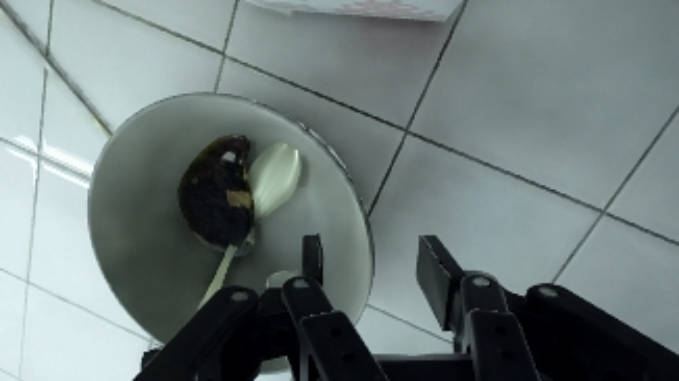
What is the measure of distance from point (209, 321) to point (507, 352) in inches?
2.87

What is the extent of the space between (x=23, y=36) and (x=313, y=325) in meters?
0.27

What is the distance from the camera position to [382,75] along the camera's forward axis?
218mm

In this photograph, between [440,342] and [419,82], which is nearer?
[419,82]

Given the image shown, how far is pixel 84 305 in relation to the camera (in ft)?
0.99

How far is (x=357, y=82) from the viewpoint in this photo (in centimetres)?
22.1

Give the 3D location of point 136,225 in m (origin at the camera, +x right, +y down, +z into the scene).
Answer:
(-0.116, 0.020, 0.220)

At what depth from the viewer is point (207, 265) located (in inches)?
9.93

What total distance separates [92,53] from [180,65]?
58 mm

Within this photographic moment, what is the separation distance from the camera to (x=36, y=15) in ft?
0.78

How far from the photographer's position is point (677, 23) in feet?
0.63

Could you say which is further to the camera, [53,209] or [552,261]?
[53,209]

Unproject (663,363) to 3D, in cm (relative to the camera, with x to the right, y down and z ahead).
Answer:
(7.4, 4.0, 9.7)

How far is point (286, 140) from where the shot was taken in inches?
8.89

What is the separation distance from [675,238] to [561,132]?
83 millimetres

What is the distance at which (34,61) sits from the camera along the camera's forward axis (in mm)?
247

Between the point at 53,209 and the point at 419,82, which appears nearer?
the point at 419,82
